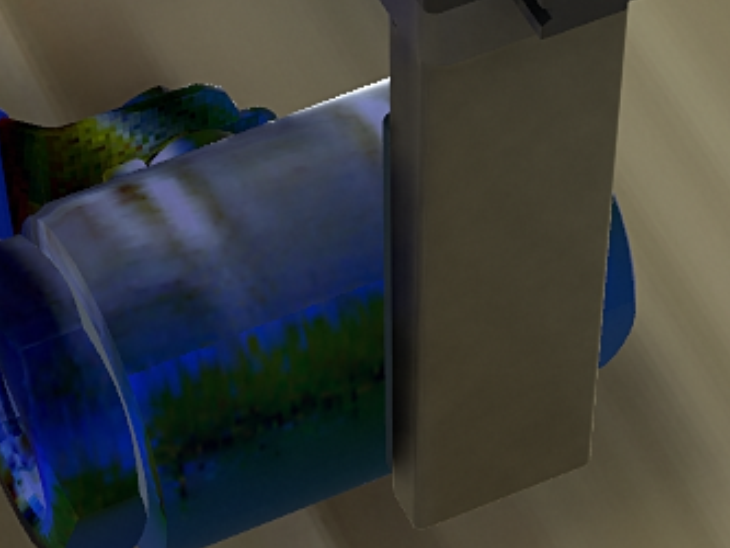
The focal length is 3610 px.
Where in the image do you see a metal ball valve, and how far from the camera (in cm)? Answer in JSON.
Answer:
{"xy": [196, 347], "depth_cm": 36.7}

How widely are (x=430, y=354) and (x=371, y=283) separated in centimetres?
4.3

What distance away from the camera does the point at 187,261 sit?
1.215ft

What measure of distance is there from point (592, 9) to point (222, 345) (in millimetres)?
117

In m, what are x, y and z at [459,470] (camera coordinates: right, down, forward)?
(0.009, 0.019, 0.348)

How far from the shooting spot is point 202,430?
0.37m

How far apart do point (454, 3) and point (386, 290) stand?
74mm

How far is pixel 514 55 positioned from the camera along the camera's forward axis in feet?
0.99

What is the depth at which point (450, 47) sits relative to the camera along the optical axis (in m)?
0.27

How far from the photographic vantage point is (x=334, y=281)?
0.37 m

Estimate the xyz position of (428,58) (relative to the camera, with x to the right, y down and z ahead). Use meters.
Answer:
(0.005, -0.016, 0.269)

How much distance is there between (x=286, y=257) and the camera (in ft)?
1.22

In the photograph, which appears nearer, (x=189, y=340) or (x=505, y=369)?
(x=505, y=369)

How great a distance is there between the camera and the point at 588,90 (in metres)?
0.31

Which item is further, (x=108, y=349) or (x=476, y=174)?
(x=108, y=349)

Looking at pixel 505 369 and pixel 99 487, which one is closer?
pixel 505 369

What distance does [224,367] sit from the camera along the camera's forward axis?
1.208 feet

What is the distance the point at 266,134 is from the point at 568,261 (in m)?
0.06
